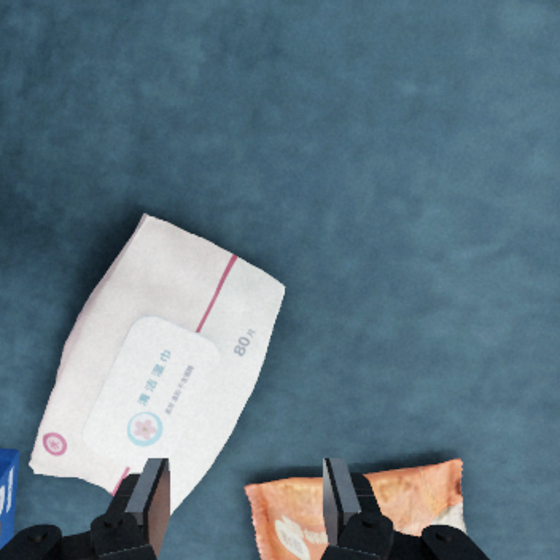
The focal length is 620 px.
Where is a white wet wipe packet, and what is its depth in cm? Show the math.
Position in the image: (134, 350)
Edge pixels: (99, 485), (218, 246)
Apparent size = sqrt((218 - 99)^2 + (485 - 246)^2) = 267 px
Physical size: about 15.7 cm
Depth = focal length * physical size / apparent size = 620 * 15.7 / 267 = 36.5 cm
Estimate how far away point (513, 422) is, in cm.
38.7
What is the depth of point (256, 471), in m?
0.40
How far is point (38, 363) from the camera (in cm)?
37.1
